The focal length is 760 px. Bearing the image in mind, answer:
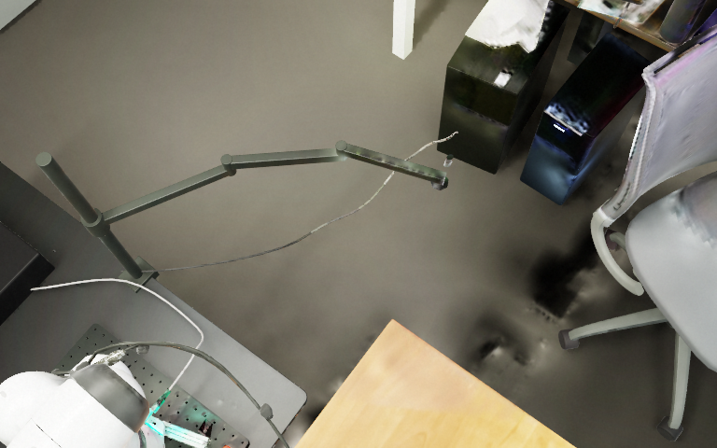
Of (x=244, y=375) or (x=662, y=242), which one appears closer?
(x=244, y=375)

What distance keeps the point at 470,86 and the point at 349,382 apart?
1101mm

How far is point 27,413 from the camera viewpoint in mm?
942

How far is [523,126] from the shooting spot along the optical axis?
8.955 ft

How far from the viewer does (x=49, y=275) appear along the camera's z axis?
1759 millimetres

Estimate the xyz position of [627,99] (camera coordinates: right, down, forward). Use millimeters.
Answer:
(807, -374, 2276)

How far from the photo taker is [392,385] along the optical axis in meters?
1.596

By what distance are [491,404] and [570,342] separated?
0.883 meters

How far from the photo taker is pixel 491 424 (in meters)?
1.557

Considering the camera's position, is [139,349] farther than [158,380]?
No

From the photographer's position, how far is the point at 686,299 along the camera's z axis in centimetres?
186.0

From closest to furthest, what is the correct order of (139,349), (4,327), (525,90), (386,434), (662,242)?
(139,349) → (386,434) → (4,327) → (662,242) → (525,90)

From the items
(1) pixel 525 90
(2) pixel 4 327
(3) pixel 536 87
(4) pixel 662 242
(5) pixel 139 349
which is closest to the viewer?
(5) pixel 139 349

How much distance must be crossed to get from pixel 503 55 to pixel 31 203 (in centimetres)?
139.5

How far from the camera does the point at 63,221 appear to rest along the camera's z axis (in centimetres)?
181.7

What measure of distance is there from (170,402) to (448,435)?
1.933ft

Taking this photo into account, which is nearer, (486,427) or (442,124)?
(486,427)

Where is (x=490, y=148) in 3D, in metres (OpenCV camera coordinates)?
(0.445, -0.253, 2.558)

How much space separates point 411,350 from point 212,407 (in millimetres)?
441

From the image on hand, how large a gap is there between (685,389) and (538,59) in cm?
106.9

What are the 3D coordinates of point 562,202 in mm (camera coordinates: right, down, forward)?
(699, -75, 2604)

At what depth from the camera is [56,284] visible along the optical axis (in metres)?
1.749

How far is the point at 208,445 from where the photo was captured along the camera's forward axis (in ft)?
5.162
